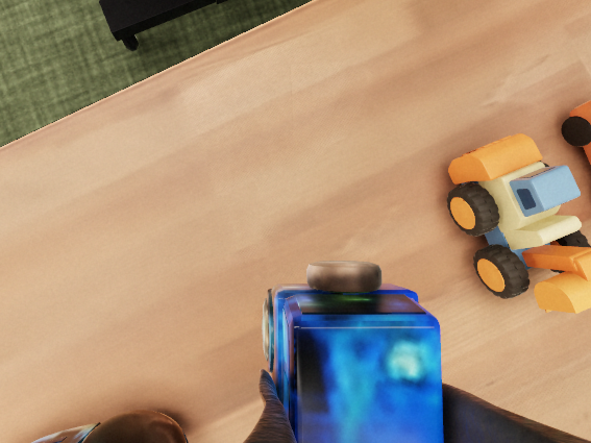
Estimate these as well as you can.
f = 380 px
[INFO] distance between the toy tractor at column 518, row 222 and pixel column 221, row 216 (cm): 18
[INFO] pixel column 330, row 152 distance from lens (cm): 27
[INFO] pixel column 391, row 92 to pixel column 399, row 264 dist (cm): 12
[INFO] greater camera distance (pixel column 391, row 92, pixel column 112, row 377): pixel column 391, row 92
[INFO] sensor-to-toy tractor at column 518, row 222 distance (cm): 25
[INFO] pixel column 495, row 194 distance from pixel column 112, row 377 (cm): 27
